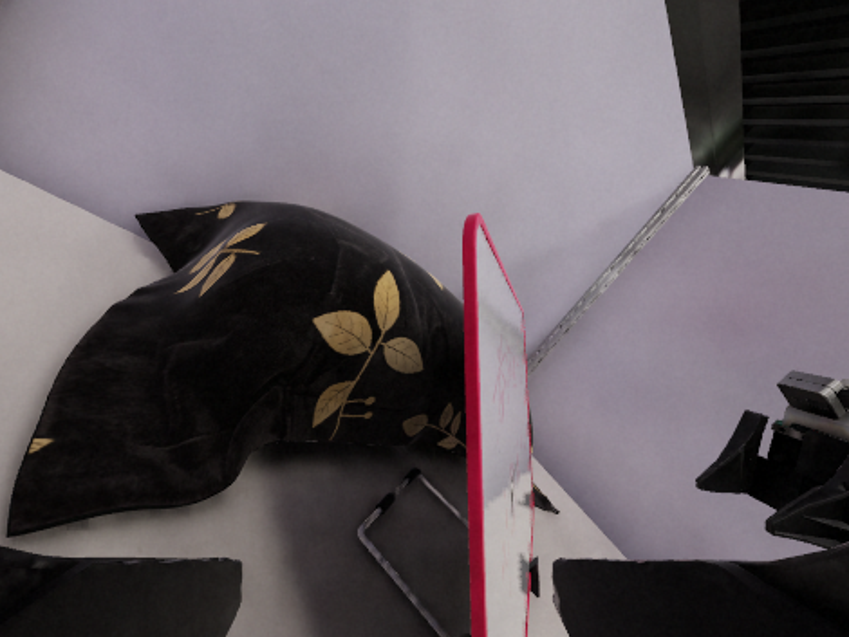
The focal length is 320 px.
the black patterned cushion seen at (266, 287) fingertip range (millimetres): 221
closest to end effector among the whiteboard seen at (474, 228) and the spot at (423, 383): whiteboard seen at (474, 228)
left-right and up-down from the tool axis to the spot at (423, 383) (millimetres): right 34; down 40
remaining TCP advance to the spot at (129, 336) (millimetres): 164
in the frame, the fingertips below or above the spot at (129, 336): below
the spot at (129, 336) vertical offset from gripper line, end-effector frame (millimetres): up 35
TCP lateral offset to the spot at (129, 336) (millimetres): left 208
